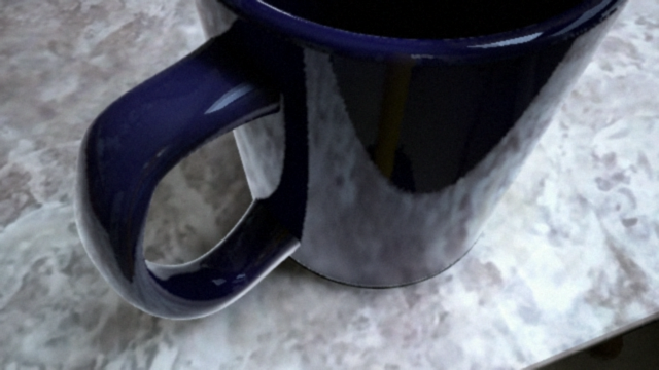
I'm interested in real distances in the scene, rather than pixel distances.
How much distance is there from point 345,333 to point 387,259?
2.9 centimetres

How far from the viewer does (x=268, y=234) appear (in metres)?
0.14

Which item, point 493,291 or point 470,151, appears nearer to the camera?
point 470,151

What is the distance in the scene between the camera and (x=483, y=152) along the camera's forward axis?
0.299 ft

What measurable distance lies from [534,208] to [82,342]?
0.14 meters

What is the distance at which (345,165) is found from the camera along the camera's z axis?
9.4cm

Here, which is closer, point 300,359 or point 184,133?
point 184,133

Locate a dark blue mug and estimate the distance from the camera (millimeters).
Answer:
(349, 192), 102 millimeters

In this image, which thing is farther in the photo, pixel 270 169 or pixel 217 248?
pixel 217 248

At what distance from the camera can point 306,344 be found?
0.14 meters

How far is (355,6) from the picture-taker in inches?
6.08

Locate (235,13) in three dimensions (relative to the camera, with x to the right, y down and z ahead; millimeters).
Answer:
(-14, -25, 75)

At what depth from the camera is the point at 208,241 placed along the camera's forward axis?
6.26 inches

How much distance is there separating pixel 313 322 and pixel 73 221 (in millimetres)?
85

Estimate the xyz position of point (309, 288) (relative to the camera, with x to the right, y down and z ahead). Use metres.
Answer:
(-0.006, 0.031, 0.151)

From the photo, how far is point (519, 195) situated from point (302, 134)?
0.338ft

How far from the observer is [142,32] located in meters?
0.21

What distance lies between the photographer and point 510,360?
14.0 centimetres
